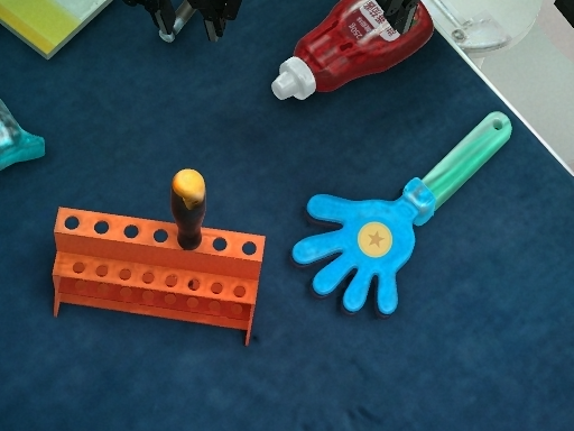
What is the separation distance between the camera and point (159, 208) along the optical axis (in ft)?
4.126

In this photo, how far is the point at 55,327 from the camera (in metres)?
1.198

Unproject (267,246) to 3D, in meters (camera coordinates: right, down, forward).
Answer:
(-0.018, 0.029, 1.250)

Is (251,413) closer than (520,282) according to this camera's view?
Yes

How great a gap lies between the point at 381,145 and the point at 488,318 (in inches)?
7.85

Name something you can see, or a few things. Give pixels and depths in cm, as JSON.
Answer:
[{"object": "orange holder", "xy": [137, 273], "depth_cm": 115.5}]

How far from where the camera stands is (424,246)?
1264 mm

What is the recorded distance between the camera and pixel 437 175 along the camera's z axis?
4.198 feet

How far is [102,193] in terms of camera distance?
1.259 meters

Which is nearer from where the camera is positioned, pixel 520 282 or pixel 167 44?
pixel 520 282

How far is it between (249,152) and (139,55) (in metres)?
0.150

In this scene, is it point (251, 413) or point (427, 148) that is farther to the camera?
point (427, 148)

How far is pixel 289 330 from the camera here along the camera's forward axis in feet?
3.988

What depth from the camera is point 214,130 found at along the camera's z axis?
1.298 metres

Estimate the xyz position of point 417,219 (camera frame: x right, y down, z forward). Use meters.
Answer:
(0.122, 0.004, 1.263)

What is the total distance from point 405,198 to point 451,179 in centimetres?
5.4

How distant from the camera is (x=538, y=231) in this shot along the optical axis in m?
1.280

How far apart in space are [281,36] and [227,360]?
13.69 inches
